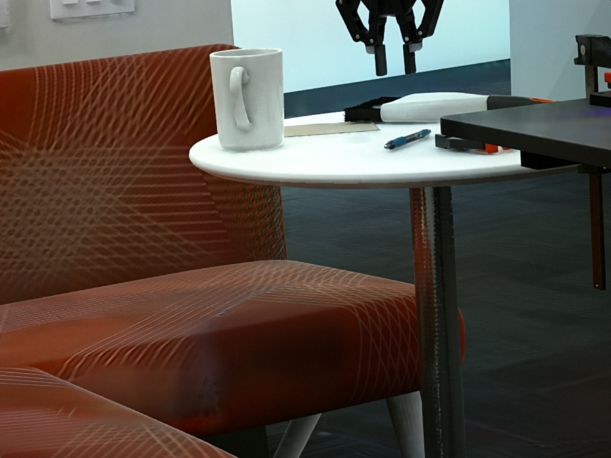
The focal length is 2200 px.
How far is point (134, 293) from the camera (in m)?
3.356
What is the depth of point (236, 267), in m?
3.520
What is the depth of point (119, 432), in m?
2.512
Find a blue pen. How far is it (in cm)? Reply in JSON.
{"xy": [397, 142], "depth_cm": 270.2}
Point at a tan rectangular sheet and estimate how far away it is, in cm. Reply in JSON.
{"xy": [311, 128], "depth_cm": 293.1}
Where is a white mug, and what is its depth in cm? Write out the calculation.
Location: (238, 75)
Edges: (214, 100), (283, 98)
Size in the image = √((283 - 214)² + (100 - 98)²) = 69 px
True size ≈ 8.7 cm
Depth = focal length · true size / size in the image = 2200 · 8.7 / 69 = 277.4 cm
